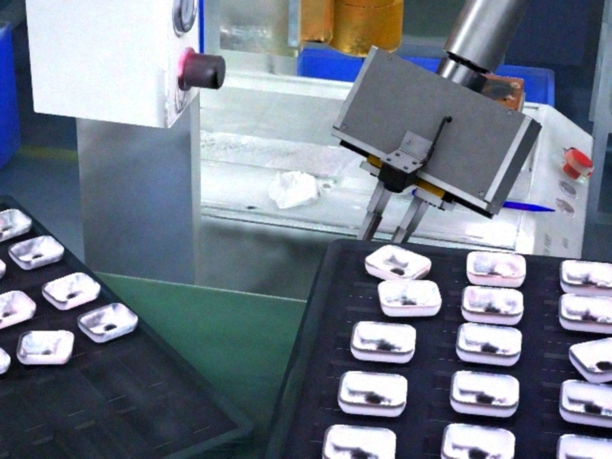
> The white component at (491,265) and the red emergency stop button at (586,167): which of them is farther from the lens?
The red emergency stop button sits farther back.
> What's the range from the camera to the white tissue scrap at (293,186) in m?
Approximately 1.29 m.
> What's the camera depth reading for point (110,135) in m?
Roughly 1.22 m from the viewpoint.
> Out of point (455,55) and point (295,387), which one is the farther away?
Point (455,55) lies farther out.
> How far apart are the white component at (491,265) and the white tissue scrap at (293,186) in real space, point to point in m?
Straight line: 0.32 m.
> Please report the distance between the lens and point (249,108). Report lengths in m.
That's 1.41 m.
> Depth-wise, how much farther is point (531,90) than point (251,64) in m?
1.16 m.
